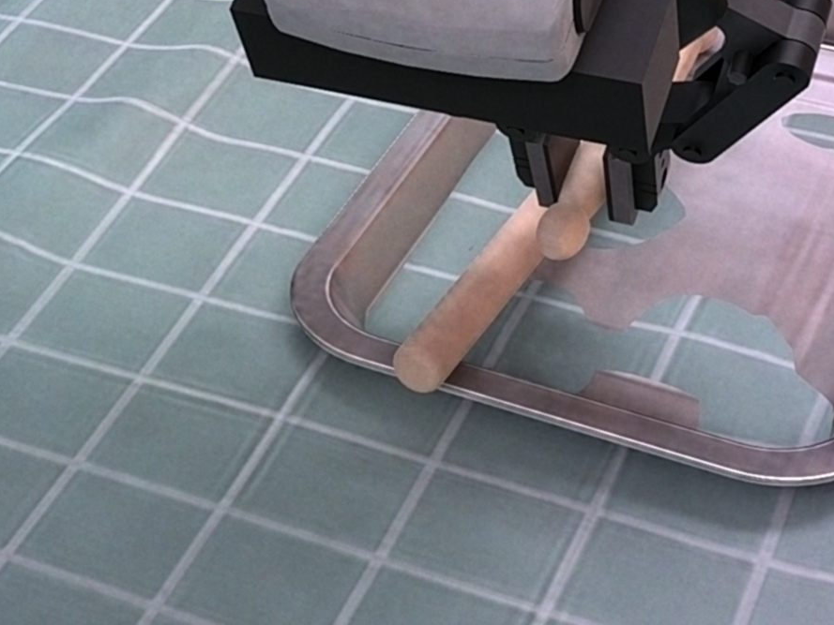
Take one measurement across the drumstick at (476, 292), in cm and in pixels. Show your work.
True size ~ 1.5 cm
Edge pixels: (458, 277), (499, 311)
Size in the image = sqrt((499 - 458)**2 + (311 - 277)**2) = 53 px
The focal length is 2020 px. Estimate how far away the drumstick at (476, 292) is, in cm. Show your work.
Distance from the camera = focal length * true size / size in the image = 2020 * 1.5 / 53 = 57.2 cm
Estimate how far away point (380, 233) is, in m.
0.64
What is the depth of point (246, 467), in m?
0.58
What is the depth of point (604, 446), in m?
0.57
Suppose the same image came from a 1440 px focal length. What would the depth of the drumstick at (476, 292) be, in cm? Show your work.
Distance from the camera = focal length * true size / size in the image = 1440 * 1.5 / 53 = 40.8 cm
